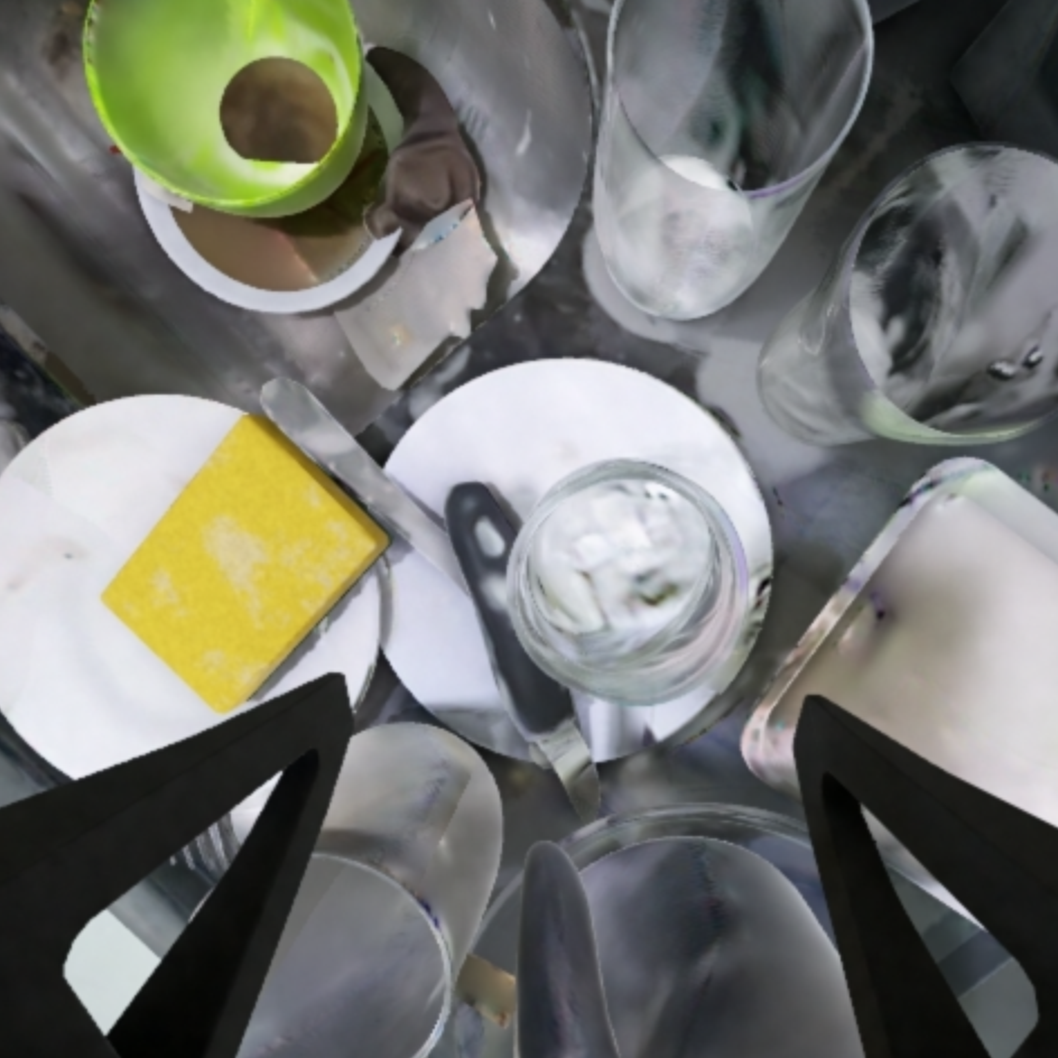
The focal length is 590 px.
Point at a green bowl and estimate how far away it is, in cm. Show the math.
Position in the image: (151, 28)
Edges: (85, 71), (367, 71)
Apparent size = 367 - 85 = 282 px
True size: about 16.1 cm
Depth = focal length * true size / apparent size = 590 * 16.1 / 282 = 33.7 cm
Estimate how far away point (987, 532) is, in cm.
24.9
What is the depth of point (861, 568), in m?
0.238
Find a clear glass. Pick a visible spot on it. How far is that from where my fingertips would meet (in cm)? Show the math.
Where the fingertips would meet: at (573, 711), depth: about 11.7 cm
Clear glass: at (590, 545), depth: about 27.1 cm
Ahead = object depth - fingertip depth = 27.1 - 11.7 = 15.4 cm
Right of the fingertips: about 0.4 cm
Down from the fingertips: about -3.9 cm
Straight-line distance = sqrt(ahead^2 + right^2 + down^2) = sqrt(15.4^2 + 0.4^2 + (-3.9)^2) = 15.9 cm
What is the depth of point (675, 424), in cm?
26.0
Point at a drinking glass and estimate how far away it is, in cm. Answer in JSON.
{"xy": [700, 146], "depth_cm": 23.8}
